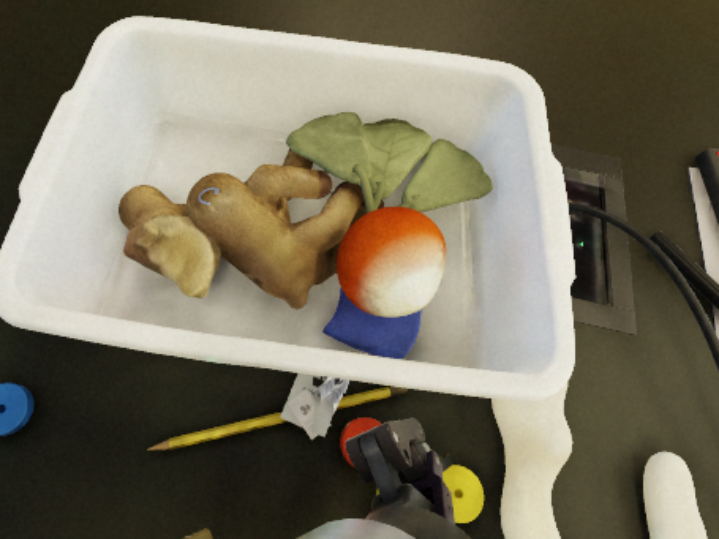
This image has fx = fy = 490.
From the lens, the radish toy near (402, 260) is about 32.9 cm away.
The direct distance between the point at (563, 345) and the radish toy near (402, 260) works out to 10.8 cm.
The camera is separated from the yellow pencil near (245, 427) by 35.9 cm.
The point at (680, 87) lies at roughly 58.2 cm from the camera.
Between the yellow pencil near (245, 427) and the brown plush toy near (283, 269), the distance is 11.8 cm.
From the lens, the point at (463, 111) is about 43.5 cm away.
